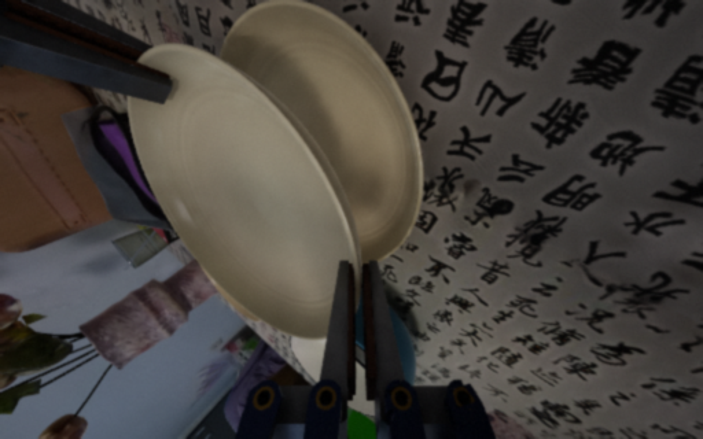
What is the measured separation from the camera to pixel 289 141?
5.12 inches

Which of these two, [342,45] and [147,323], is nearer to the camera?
[342,45]

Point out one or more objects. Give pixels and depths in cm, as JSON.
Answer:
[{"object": "mottled pinkish vase", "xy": [168, 306], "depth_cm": 56.1}, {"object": "beige plate", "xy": [229, 126], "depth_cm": 15.0}, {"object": "dried flowers", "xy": [32, 350], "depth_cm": 40.9}, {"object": "clear glass cup", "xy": [146, 246], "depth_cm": 61.4}]

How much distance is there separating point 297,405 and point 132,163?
0.534 metres

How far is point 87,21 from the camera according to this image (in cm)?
11.3

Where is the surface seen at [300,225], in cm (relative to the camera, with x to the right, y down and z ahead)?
(-3.3, 0.4, 16.0)

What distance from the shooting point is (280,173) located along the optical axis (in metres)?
0.146

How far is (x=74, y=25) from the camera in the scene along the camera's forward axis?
110 mm

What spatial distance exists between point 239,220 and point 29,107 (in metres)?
0.506

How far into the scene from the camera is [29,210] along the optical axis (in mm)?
463

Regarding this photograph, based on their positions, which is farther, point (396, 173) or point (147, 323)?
point (147, 323)

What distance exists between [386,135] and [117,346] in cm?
67.1

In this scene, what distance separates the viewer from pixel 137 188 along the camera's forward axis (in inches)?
18.10

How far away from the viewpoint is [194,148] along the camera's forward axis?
18.3 centimetres

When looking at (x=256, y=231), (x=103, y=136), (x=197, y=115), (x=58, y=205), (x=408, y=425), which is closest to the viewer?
(x=408, y=425)

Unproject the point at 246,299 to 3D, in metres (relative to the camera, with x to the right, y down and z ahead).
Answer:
(-0.094, 0.072, 0.224)

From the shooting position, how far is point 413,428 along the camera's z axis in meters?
0.068

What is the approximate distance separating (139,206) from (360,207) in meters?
0.476
